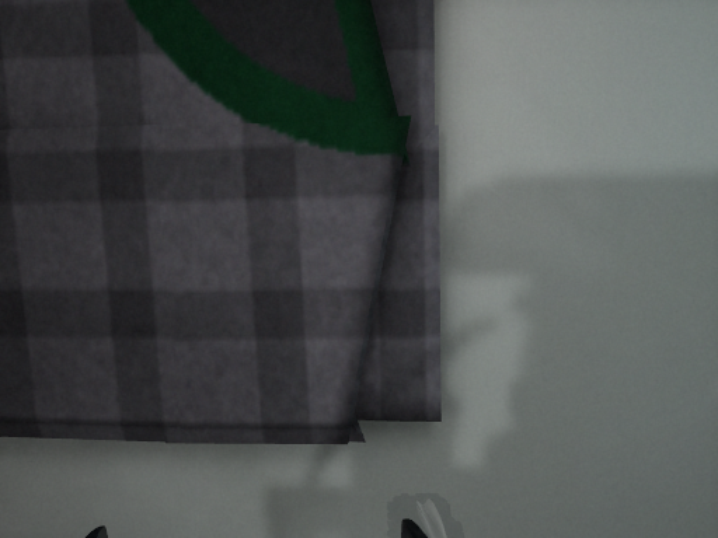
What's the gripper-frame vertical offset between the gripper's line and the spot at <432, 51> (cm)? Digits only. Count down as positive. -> -5.6
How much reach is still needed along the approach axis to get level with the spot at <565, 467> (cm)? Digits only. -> 8.7
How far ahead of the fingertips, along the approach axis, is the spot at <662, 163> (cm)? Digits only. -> 10.6
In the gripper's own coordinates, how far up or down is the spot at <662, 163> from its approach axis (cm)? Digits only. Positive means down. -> -2.7
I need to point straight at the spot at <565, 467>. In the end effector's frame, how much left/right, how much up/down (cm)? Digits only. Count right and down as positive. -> (8.2, 6.3)
